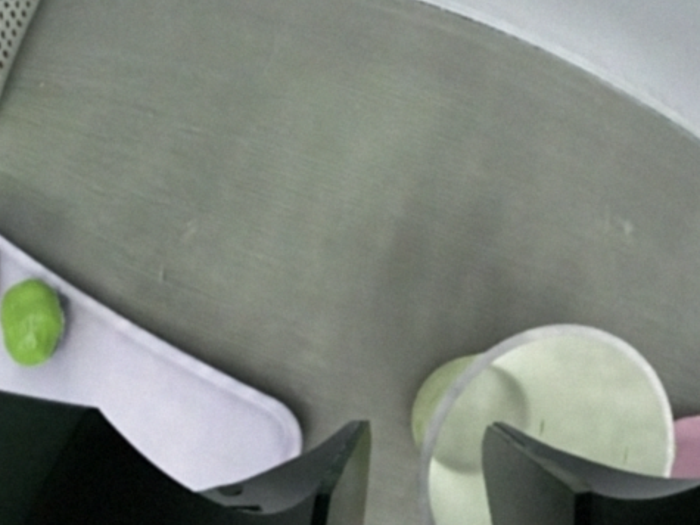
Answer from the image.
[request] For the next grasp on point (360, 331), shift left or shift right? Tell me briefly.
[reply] Relative to my fingers, point (360, 331) is on my left.
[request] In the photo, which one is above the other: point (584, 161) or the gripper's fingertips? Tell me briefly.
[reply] In the photo, point (584, 161) is above the gripper's fingertips.
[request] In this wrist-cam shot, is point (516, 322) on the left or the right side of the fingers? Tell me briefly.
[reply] Point (516, 322) lies to the gripper's right.
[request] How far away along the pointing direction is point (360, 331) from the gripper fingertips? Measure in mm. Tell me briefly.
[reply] For the fingertips to be even with point (360, 331), the arm must advance 93mm.
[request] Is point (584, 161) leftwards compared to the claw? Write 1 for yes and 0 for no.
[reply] 0
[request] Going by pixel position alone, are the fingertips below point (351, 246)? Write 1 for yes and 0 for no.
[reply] 1.
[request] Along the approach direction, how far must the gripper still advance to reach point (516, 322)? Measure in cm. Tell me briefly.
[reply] Measured along the approach axis, the fingertips are short of point (516, 322) by 10.3cm.
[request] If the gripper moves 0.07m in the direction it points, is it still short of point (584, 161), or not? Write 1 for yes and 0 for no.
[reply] 1
